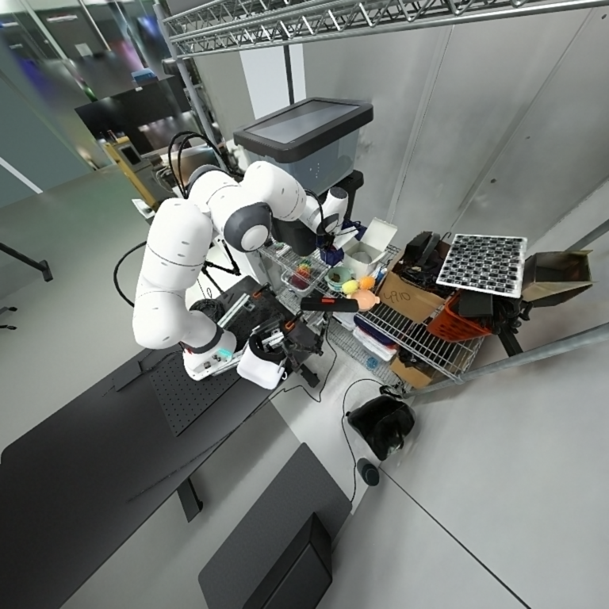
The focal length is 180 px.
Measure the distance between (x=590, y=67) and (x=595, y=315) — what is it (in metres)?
1.015

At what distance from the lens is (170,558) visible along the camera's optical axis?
1.021 metres

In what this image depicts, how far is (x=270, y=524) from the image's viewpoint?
3.431ft

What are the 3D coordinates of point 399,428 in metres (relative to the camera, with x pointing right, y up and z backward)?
(0.481, -0.630, -0.920)

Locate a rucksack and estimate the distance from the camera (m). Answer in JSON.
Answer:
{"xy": [384, 415], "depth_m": 0.999}

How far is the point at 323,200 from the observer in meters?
0.942

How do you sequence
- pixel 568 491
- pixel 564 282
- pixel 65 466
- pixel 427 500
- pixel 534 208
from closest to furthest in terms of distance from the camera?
pixel 568 491 < pixel 564 282 < pixel 427 500 < pixel 65 466 < pixel 534 208

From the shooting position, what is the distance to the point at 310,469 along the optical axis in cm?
115.6

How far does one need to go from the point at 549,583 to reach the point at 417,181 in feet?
5.632

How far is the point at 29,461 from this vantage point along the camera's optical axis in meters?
0.681

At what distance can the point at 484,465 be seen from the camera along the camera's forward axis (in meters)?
0.501

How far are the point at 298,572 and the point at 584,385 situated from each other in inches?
46.39

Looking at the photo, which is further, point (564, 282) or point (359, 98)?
point (359, 98)

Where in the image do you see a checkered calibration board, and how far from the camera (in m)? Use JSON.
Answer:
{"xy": [496, 259], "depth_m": 0.605}

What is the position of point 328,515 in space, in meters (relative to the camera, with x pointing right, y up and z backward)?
(0.139, -1.210, -1.041)

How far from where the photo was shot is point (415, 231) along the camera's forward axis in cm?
155.1

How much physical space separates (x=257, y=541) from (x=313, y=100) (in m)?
2.388

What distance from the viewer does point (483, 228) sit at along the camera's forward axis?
123.4 centimetres

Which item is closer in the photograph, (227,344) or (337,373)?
(227,344)

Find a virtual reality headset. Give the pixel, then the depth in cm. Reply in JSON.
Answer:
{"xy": [255, 366], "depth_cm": 64.0}
